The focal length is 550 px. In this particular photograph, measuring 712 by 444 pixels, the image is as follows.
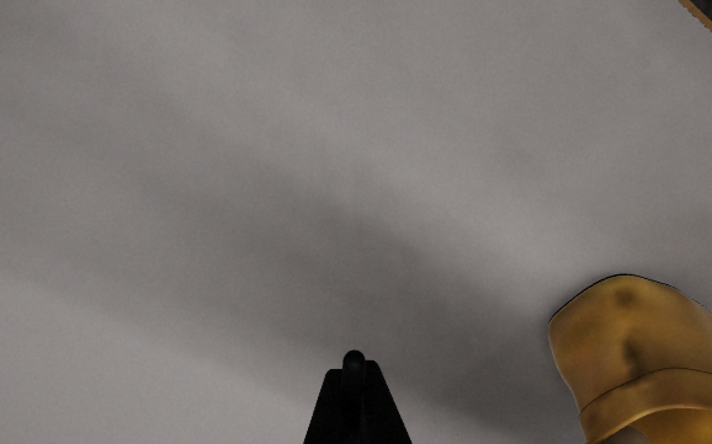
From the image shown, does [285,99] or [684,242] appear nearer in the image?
[285,99]

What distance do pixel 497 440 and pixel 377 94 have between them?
25.7 cm

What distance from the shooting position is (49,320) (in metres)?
0.313

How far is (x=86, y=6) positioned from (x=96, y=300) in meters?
0.161

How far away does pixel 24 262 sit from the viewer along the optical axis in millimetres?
287

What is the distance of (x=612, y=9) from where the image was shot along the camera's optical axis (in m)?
0.206

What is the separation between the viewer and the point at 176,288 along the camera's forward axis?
294 millimetres

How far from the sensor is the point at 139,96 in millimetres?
230

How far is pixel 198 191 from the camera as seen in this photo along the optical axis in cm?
25.7

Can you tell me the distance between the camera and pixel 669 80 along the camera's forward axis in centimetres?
22.1

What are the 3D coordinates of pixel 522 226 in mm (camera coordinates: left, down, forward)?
(-78, 3, 264)

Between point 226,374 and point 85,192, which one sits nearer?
point 85,192

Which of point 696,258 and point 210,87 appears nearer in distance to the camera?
point 210,87

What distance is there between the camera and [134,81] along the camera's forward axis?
22.7cm

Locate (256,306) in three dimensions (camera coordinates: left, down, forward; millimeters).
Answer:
(55, 47, 301)

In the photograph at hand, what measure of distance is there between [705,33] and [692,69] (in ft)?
0.043

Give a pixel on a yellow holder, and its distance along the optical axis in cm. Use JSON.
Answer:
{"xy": [611, 342], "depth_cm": 25.4}
